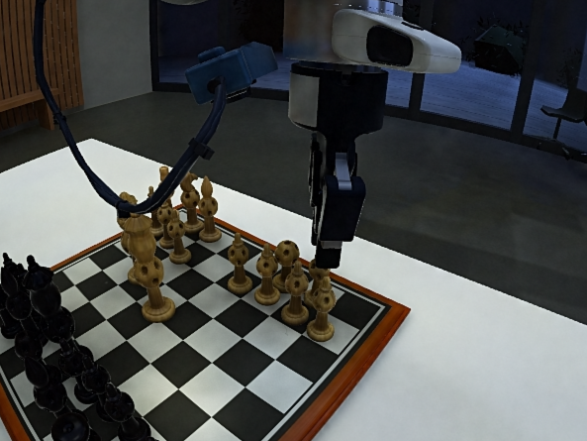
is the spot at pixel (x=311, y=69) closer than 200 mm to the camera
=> no
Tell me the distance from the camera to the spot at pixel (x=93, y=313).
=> The depth is 346 mm.
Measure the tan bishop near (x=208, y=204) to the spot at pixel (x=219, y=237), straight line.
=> My estimate is 50 mm.
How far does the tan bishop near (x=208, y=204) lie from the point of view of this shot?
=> About 449 mm from the camera.
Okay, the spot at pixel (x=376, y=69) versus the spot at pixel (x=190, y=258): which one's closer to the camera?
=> the spot at pixel (x=376, y=69)
